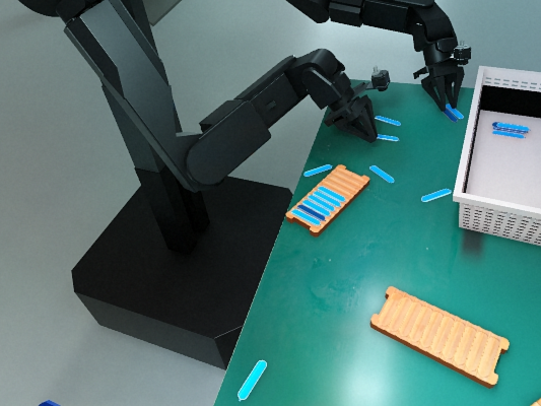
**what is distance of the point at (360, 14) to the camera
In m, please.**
1.0 m

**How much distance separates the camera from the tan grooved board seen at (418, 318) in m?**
0.6 m

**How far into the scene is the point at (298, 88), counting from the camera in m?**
0.8 m

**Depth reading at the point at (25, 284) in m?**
1.7 m

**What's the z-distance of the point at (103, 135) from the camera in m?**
2.3 m

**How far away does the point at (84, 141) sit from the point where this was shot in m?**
2.3 m

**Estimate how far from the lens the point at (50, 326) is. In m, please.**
1.5 m

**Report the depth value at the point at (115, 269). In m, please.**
1.4 m

